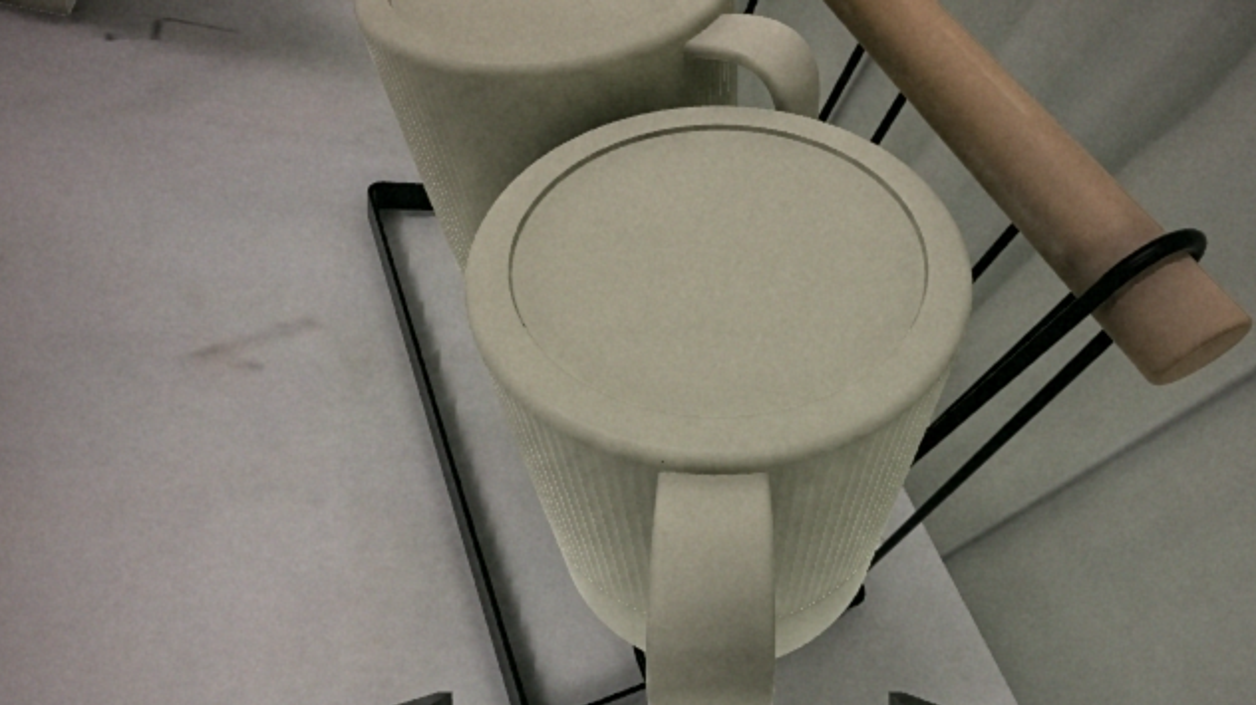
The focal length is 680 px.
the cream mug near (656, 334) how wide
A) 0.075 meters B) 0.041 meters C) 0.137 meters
A

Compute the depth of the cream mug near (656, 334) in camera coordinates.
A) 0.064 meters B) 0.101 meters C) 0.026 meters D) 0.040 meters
B

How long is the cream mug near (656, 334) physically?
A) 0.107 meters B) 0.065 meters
A

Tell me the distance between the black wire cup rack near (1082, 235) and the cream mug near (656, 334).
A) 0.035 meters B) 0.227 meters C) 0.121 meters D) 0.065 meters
D

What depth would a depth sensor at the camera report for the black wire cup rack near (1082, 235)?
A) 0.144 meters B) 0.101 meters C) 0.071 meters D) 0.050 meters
B

